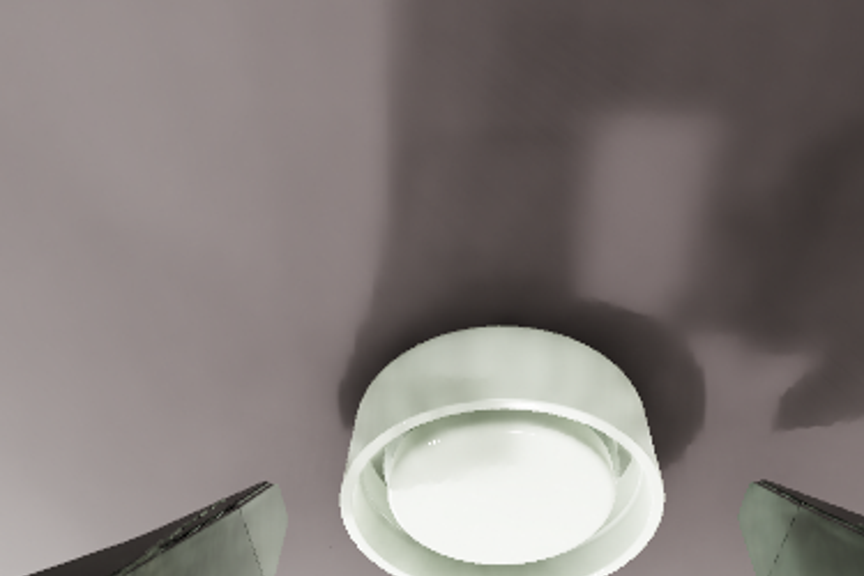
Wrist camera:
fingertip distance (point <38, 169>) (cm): 9.5
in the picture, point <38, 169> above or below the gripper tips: above
